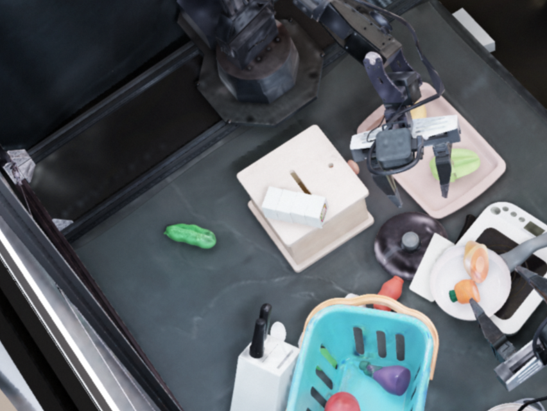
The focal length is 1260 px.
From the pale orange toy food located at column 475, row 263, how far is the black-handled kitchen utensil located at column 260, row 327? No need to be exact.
0.3 metres
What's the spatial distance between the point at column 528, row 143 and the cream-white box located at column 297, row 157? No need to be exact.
0.4 metres
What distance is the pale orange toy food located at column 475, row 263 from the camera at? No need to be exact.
1.8 metres
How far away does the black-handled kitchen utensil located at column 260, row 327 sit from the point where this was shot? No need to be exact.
1.7 metres
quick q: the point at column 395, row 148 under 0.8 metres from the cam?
no
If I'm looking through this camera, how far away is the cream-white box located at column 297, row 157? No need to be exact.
1.9 metres
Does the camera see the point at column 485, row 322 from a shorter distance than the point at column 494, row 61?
yes
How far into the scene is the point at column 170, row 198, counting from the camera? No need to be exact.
2.1 metres
